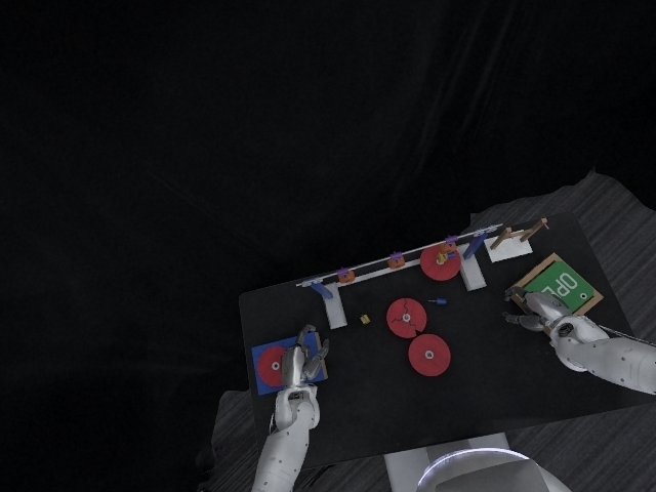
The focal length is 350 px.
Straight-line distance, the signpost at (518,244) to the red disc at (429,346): 44.6 cm.
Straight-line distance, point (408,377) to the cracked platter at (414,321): 18.0 cm.
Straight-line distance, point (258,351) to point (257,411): 20.4 cm.
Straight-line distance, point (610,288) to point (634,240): 99.0 cm.
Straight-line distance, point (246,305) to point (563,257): 107.8 cm.
